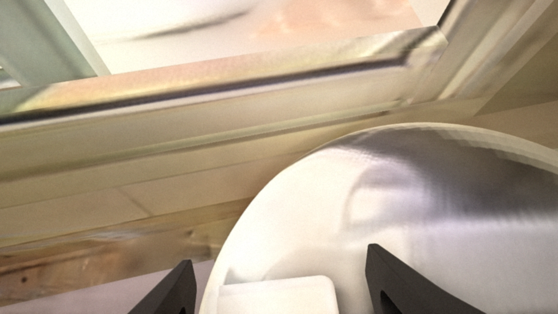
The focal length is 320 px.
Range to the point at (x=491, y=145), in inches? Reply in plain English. About 6.7 in.
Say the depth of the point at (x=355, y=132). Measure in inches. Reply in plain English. I'd say 8.0 in.
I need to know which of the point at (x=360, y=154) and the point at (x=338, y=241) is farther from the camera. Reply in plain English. It's the point at (x=360, y=154).
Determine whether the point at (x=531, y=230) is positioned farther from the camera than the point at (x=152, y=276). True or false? false
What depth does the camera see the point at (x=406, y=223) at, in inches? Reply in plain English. The point at (x=406, y=223) sits about 5.2 in away.
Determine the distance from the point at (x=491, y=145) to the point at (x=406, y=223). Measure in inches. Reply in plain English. 3.0 in
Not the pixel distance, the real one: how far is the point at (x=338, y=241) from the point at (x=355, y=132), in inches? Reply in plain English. Approximately 3.5 in.
